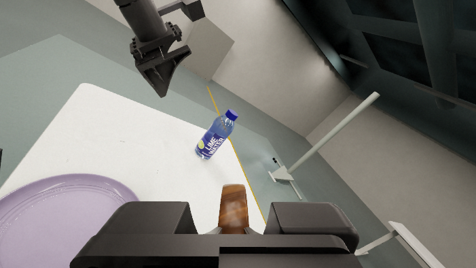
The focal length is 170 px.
(1) For the next grasp on the blue drink bottle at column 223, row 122, shift left or shift right?
a) left
b) right
Solution: a
(2) Along the gripper's forward direction, how far do the fingertips have left to the blue drink bottle?
a) 8.4 inches
b) 17.4 inches
c) 35.7 inches
d) 4.1 inches
Solution: b
